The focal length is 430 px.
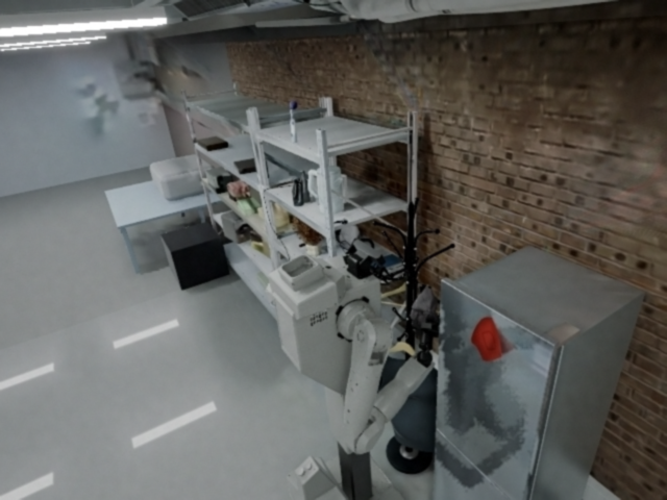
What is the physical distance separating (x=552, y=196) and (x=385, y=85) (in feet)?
4.131

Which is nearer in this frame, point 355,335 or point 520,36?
point 355,335

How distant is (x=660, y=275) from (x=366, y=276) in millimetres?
1089

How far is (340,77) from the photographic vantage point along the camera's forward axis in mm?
3017

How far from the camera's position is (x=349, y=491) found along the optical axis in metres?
2.187

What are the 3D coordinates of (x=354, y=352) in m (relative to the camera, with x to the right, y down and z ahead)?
(0.077, 0.371, 1.537)

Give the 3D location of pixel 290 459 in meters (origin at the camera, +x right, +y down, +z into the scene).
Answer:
(-0.280, 1.358, 2.753)

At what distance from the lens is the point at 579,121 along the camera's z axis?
1.664 metres

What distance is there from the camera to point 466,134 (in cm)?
217.6

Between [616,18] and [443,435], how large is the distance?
1.858 meters

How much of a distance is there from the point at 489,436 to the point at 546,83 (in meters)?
1.467

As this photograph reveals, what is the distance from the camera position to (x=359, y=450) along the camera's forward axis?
1.594 metres

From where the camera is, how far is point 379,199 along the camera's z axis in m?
2.721

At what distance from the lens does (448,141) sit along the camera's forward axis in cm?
229.6

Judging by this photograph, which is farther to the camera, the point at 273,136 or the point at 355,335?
the point at 273,136

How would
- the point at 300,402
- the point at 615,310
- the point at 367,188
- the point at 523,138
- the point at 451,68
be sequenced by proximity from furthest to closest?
1. the point at 300,402
2. the point at 367,188
3. the point at 451,68
4. the point at 523,138
5. the point at 615,310

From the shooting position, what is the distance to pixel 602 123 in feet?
5.228
